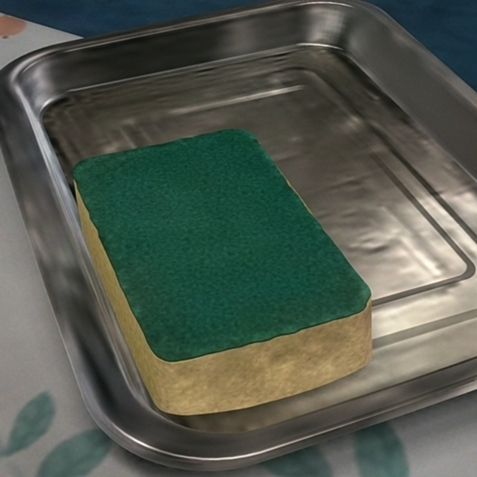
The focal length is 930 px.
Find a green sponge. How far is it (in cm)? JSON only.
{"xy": [239, 303], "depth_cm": 26.6}
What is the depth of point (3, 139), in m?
0.359
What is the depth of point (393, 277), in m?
0.318
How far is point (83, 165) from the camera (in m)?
0.324
